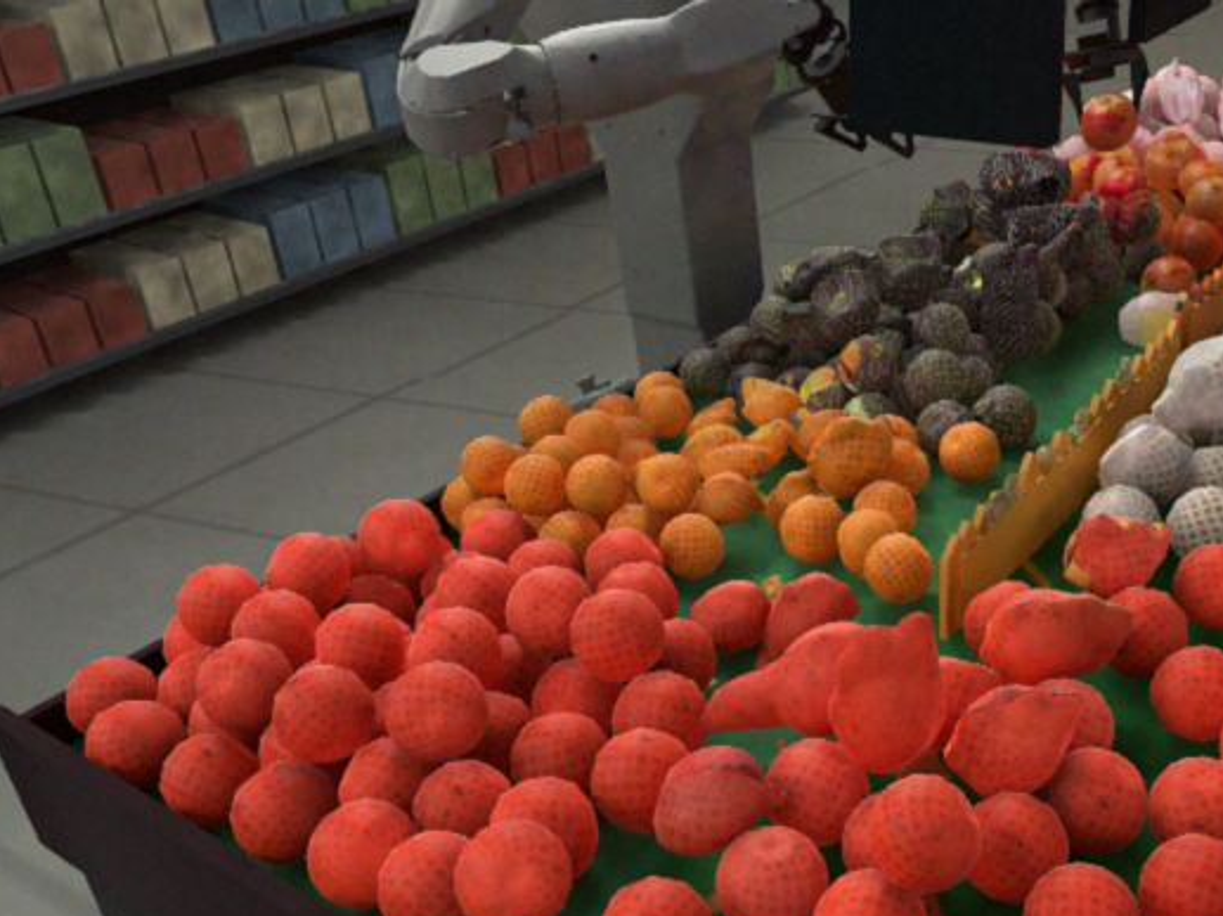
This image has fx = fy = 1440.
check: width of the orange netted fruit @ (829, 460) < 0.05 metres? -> No.
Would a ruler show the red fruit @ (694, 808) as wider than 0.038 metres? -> Yes.
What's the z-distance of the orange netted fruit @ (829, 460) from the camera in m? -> Around 1.54 metres.
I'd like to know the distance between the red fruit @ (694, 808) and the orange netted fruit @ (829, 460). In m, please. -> Around 0.57 metres.
